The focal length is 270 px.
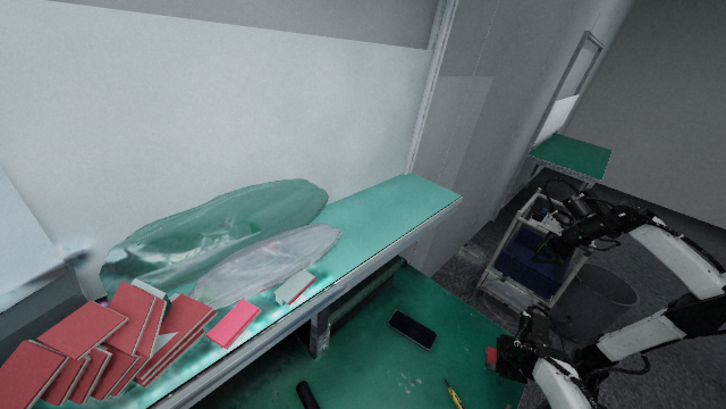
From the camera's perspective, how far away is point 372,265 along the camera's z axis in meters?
0.631

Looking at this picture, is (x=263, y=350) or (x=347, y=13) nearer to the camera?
(x=263, y=350)

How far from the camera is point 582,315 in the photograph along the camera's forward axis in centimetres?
191.2

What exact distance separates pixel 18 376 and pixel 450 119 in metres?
1.280

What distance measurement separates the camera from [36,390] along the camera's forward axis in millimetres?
295

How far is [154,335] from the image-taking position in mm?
341

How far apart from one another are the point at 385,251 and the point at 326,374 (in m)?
0.416

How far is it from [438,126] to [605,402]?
2.029 metres

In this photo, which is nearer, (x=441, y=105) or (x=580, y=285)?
(x=441, y=105)

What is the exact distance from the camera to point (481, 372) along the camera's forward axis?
83.5 cm

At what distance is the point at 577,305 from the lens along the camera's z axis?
1920 millimetres

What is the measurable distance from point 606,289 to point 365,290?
218.5 centimetres

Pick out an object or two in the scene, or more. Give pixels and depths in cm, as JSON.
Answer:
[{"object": "dark phone", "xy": [419, 332], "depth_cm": 90.8}]

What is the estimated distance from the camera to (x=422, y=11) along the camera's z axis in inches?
28.83

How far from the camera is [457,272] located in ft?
8.102

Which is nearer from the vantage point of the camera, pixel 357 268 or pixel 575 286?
pixel 357 268

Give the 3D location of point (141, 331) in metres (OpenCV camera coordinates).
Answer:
(-0.274, 0.156, 0.339)

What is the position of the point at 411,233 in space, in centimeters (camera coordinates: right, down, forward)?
(12.6, 7.5, 71.7)
